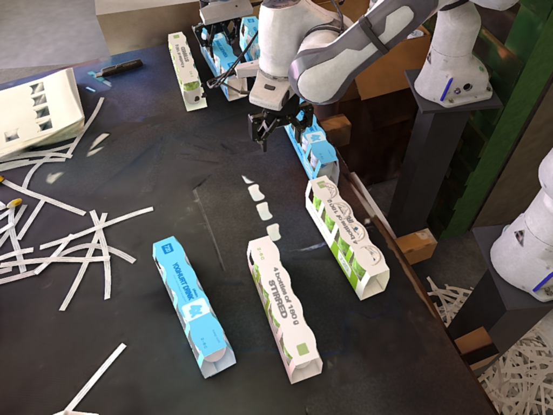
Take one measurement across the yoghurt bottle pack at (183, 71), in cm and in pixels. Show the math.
Physical size ~ 6.5 cm
Edges: (176, 73), (196, 68)
Apparent size = sqrt((196 - 176)**2 + (73 - 68)**2) = 21 px
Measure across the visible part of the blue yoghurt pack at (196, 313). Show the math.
Physical size ~ 28.5 cm
Edges: (165, 238), (221, 371)
Apparent size = sqrt((221 - 165)**2 + (371 - 238)**2) = 144 px
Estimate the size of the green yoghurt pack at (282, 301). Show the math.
Physical size ~ 28.5 cm
Edges: (259, 238), (309, 377)
Apparent size = sqrt((309 - 259)**2 + (377 - 238)**2) = 148 px
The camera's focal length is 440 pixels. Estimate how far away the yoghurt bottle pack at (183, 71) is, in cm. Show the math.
Distance from the camera = focal length * physical size / apparent size = 440 * 6.5 / 21 = 136.2 cm
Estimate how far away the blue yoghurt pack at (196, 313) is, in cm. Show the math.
Distance from the camera = focal length * physical size / apparent size = 440 * 28.5 / 144 = 87.1 cm
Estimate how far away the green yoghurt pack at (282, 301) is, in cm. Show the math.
Distance from the camera = focal length * physical size / apparent size = 440 * 28.5 / 148 = 84.7 cm
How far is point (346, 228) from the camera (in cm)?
91.2
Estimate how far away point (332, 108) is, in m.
1.733
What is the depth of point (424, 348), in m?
0.854
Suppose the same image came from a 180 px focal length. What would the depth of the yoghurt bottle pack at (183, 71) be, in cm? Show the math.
Distance from the camera = focal length * physical size / apparent size = 180 * 6.5 / 21 = 55.7 cm
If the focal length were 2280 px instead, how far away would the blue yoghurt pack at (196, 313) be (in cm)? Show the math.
Distance from the camera = focal length * physical size / apparent size = 2280 * 28.5 / 144 = 451.2 cm
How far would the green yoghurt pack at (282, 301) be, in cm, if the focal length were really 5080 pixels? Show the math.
Distance from the camera = focal length * physical size / apparent size = 5080 * 28.5 / 148 = 978.2 cm
